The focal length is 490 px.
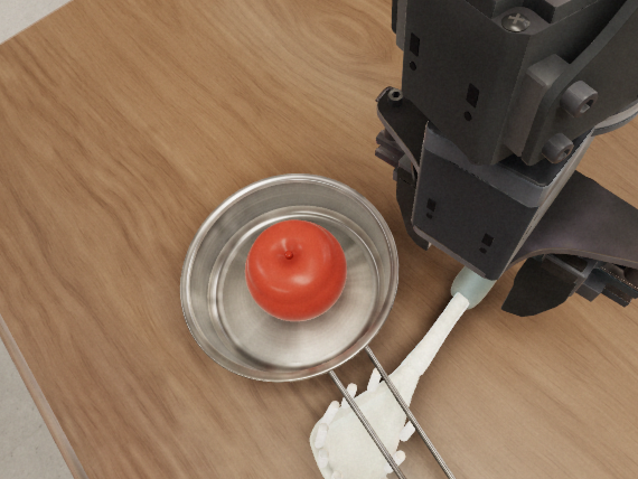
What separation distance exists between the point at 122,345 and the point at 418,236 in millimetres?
151

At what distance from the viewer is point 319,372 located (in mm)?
192

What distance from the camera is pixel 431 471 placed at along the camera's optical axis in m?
0.20

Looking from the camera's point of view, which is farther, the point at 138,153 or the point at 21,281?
the point at 138,153

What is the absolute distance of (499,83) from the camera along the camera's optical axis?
78 mm

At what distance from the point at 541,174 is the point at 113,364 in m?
0.21

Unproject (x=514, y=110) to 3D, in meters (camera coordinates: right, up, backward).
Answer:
(0.033, 0.022, -0.082)

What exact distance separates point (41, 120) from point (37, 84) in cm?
3.4

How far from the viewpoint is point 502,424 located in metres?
0.20

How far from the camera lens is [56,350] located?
24.0cm

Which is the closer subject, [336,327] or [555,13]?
[555,13]

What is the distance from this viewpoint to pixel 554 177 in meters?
0.10

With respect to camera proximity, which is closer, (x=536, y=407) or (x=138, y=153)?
(x=536, y=407)

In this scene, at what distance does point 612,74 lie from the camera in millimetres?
76

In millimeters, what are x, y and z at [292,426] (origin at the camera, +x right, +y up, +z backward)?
(-11, -81, -210)

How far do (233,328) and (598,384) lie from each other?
161 mm

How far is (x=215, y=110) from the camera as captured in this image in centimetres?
29.7
